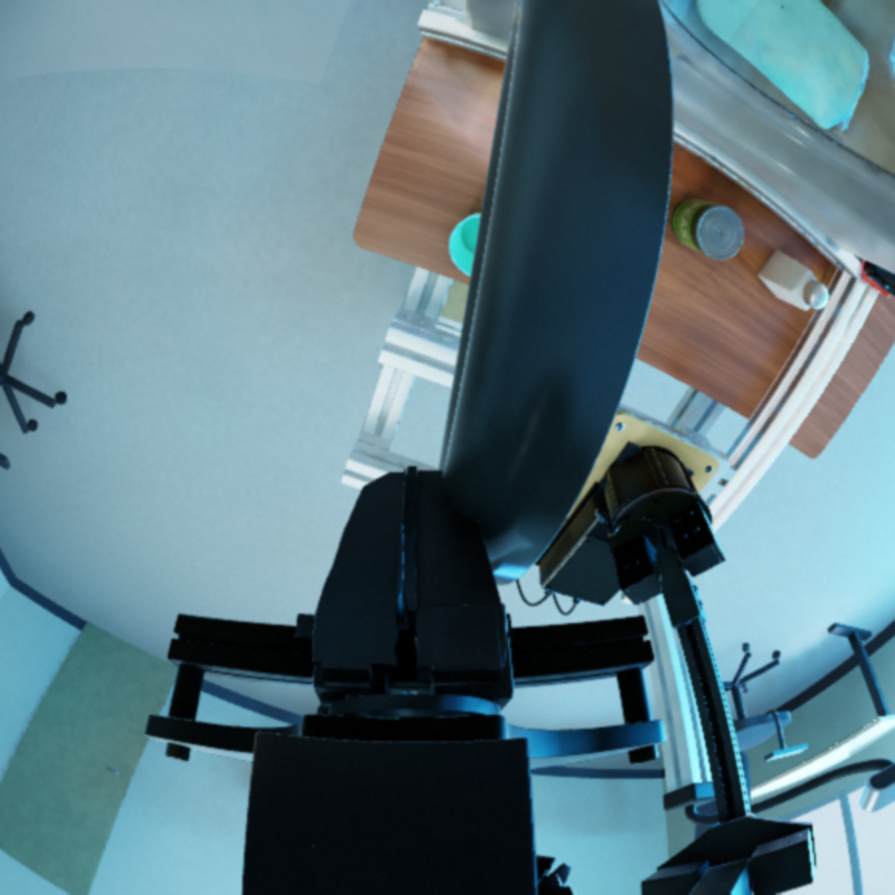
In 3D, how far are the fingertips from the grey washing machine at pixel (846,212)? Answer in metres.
around 0.353 metres
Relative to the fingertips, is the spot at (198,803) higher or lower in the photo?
lower
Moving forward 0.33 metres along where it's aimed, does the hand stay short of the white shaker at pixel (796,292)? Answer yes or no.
no
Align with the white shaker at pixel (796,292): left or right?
right
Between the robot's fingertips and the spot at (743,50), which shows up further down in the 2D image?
the robot's fingertips
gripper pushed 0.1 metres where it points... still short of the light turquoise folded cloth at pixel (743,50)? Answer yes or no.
yes
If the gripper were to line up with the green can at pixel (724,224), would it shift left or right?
right
